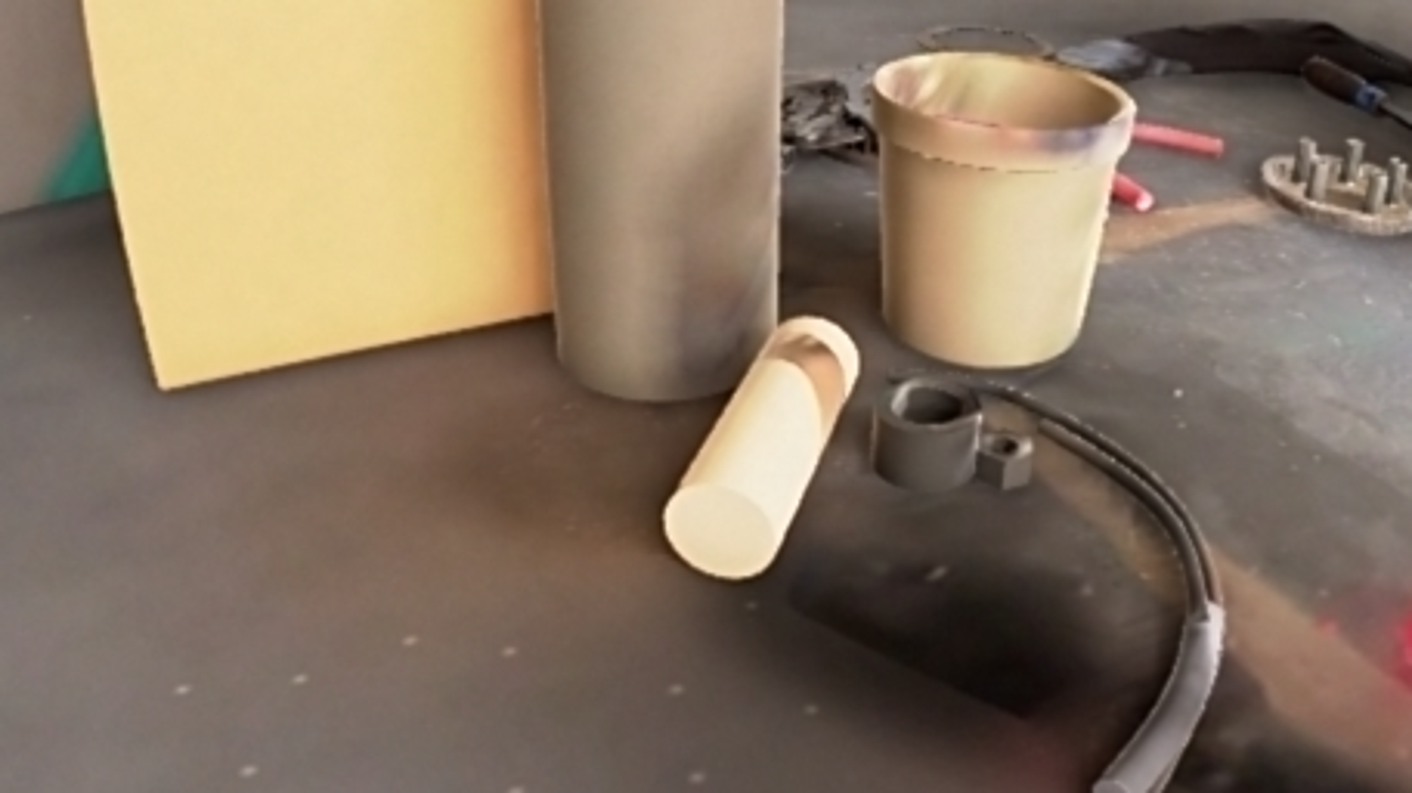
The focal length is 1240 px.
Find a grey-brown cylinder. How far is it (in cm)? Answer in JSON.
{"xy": [670, 13], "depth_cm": 40.2}
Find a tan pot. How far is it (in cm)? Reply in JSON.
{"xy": [949, 277], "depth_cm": 49.1}
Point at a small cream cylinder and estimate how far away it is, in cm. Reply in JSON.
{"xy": [784, 391], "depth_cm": 42.0}
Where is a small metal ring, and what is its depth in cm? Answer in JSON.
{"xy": [936, 416], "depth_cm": 45.4}
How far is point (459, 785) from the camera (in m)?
0.302
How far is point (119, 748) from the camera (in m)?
0.294
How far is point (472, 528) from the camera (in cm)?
39.9
